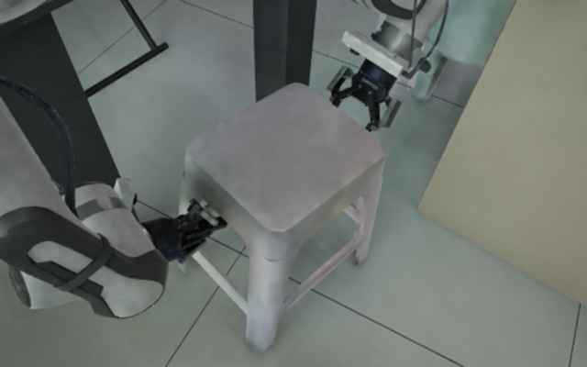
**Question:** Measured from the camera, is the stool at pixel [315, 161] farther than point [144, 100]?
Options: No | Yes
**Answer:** No

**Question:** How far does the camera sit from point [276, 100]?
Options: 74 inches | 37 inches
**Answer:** 37 inches

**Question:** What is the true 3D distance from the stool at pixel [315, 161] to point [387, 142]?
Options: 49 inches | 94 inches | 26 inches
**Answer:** 26 inches

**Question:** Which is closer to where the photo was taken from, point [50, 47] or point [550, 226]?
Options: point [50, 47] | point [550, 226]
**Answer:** point [50, 47]

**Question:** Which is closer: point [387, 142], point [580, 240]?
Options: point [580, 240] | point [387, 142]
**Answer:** point [580, 240]

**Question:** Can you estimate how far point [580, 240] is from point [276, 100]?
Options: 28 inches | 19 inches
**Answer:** 28 inches

